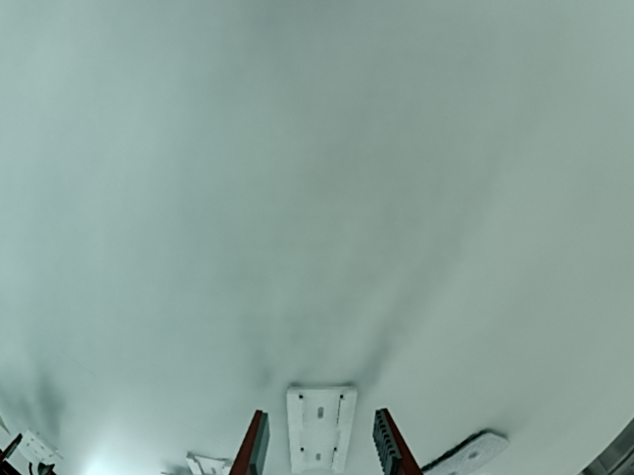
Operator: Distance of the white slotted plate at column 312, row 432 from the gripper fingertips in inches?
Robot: 1.8
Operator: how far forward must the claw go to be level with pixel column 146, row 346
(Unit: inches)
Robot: 0.6
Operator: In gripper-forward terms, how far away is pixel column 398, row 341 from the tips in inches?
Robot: 0.5
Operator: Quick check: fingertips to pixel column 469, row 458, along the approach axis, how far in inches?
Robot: 1.8
